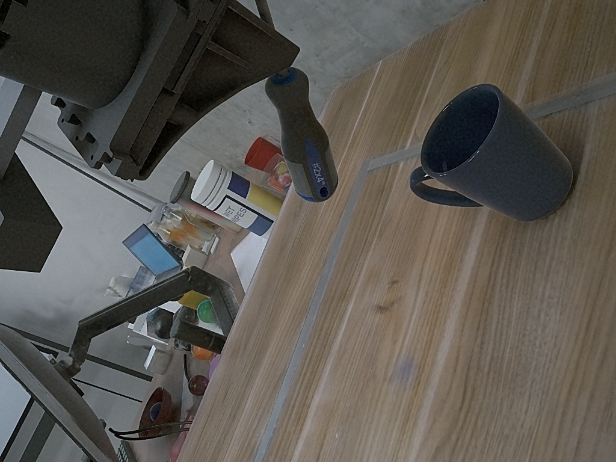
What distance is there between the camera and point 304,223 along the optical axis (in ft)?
2.853

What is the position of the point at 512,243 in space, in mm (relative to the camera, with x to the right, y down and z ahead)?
(179, 11, 471)

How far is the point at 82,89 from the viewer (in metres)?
0.230

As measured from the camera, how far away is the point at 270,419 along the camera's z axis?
2.230 ft

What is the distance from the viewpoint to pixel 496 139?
15.41 inches

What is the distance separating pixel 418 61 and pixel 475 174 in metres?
0.434

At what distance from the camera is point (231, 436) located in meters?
0.746

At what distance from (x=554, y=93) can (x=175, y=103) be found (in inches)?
15.48

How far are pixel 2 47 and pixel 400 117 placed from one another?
612 mm

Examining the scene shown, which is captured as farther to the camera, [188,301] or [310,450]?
[188,301]

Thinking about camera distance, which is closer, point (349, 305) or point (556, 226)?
point (556, 226)

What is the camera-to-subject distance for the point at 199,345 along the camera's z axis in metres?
0.961

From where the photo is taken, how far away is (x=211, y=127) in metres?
1.511

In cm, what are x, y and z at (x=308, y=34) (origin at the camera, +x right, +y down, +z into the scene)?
(0.1, -34.3, 93.6)

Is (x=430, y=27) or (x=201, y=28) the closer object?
(x=201, y=28)

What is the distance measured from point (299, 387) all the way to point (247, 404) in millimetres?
129

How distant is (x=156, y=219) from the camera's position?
2.197 m
